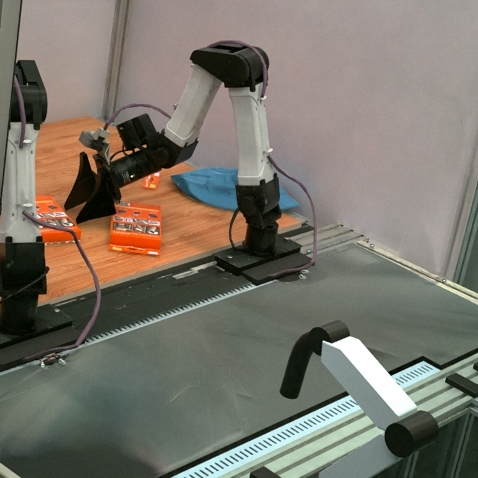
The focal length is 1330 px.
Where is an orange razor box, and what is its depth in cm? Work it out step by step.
Location: (146, 220)
Opposite edges: (110, 225), (161, 230)
Apparent size = √((161 − 110)² + (230 − 225)²) = 51 px
True size ≈ 10.1 cm
Distance = focal length × true size ÷ apparent size = 1330 × 10.1 ÷ 51 = 263.4 cm
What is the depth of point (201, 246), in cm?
269.5
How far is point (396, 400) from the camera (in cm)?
170.3
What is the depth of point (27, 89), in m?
2.178
